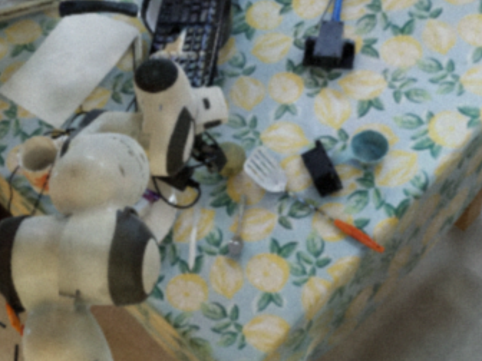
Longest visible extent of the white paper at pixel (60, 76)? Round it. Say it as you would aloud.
One foot

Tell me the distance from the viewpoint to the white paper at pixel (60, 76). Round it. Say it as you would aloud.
Seven feet

